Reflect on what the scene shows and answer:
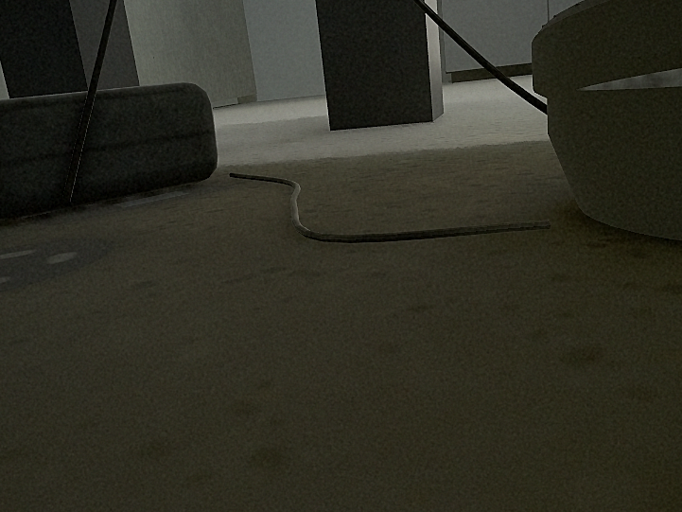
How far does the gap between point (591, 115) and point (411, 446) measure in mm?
166

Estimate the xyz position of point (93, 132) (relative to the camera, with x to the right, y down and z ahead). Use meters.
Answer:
(-0.176, -0.088, 0.456)

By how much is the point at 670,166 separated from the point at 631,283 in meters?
0.050

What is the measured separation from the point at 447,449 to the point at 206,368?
74mm

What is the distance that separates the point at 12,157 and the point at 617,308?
392 millimetres

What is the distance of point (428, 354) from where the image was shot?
0.161 metres

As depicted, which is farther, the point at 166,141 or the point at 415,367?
the point at 166,141

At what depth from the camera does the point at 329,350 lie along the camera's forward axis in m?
0.170

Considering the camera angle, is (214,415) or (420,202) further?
(420,202)

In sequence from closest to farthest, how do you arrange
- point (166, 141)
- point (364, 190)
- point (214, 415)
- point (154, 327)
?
point (214, 415), point (154, 327), point (364, 190), point (166, 141)

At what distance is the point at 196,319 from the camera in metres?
0.206

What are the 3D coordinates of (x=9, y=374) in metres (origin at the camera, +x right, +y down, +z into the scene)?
(-0.093, 0.033, 0.179)

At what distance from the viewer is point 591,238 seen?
9.59 inches

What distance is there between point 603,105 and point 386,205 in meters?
0.140

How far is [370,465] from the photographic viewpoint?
0.118 metres

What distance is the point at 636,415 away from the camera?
12.4cm

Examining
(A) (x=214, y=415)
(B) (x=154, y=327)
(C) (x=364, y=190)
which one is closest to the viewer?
(A) (x=214, y=415)

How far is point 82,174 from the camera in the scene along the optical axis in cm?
44.8

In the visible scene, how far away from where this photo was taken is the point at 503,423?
127 mm

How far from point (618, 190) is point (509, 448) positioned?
155 millimetres

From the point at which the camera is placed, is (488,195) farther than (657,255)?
Yes

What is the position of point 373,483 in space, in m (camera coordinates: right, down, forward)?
(0.006, 0.040, 0.113)

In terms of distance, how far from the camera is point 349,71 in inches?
33.11
